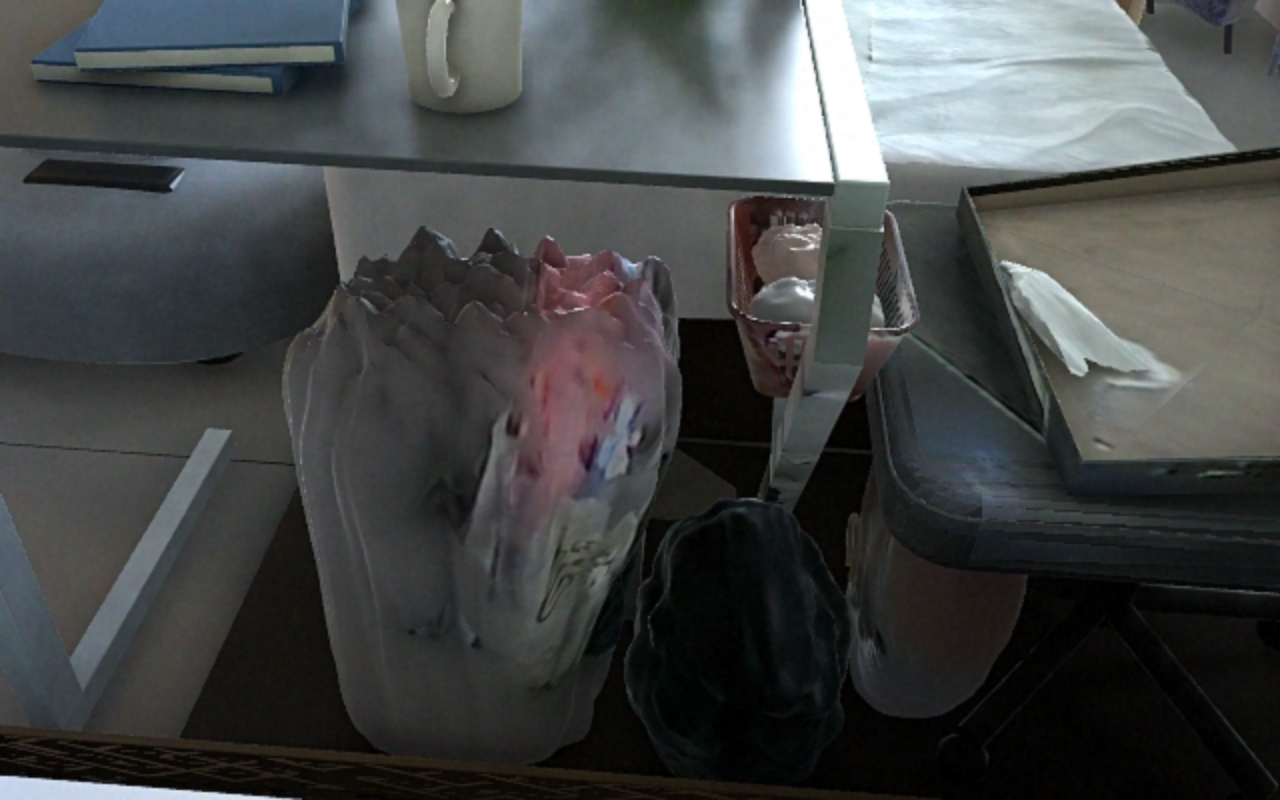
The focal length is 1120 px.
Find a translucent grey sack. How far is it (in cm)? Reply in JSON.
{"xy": [459, 453], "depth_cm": 76.8}
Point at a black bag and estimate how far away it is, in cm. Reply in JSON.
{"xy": [761, 681], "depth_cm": 88.9}
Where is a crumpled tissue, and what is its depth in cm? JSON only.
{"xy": [1029, 285], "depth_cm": 90.0}
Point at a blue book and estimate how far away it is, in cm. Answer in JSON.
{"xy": [223, 81], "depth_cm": 68.2}
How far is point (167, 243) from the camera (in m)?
1.303
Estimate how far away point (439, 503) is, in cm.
79.7
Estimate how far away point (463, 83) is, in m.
0.663
